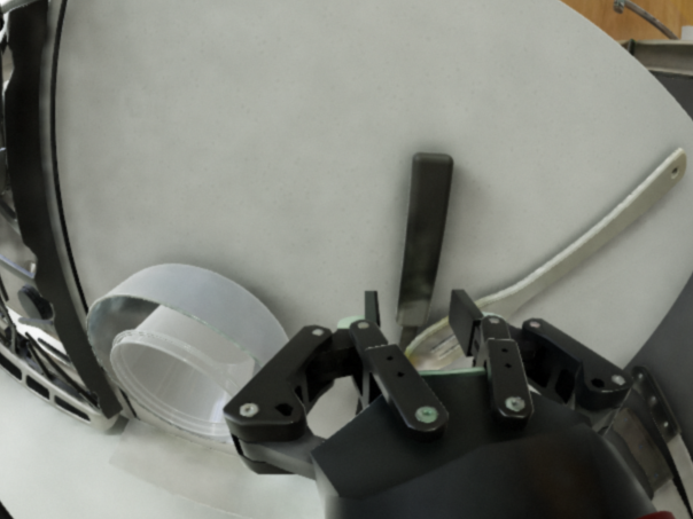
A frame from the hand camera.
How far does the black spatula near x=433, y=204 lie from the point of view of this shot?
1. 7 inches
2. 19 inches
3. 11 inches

1.

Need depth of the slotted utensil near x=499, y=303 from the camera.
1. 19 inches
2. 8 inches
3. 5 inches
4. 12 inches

2.

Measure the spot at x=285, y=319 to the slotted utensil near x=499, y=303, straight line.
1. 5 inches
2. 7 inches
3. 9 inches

2.

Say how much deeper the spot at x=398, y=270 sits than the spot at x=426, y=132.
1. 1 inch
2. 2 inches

2.

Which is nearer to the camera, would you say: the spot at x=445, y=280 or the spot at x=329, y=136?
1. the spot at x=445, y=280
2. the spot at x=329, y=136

2.

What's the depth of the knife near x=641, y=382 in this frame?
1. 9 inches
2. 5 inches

1.

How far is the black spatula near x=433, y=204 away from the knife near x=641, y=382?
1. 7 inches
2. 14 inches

2.

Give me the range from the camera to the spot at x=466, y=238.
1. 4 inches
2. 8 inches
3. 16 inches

2.

